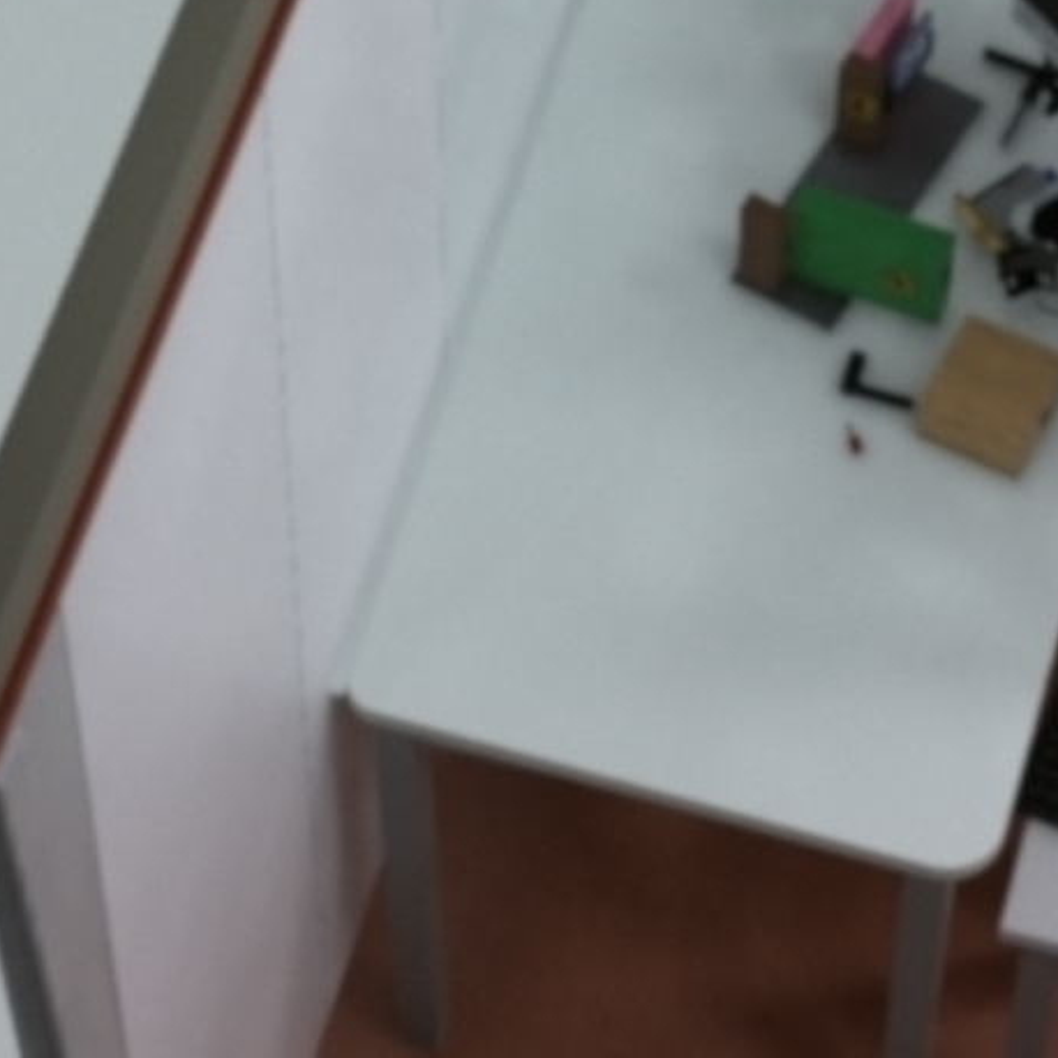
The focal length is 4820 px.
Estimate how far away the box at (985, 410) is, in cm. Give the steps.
Actual size: about 11.9 cm
Opposite edges: (965, 456), (1019, 335)
Apparent size = sqrt((1019 - 965)^2 + (456 - 335)^2) = 133 px
Depth = focal length * actual size / apparent size = 4820 * 11.9 / 133 = 431.3 cm
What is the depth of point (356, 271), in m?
3.88
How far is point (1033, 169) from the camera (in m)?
4.44
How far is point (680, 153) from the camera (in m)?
4.52
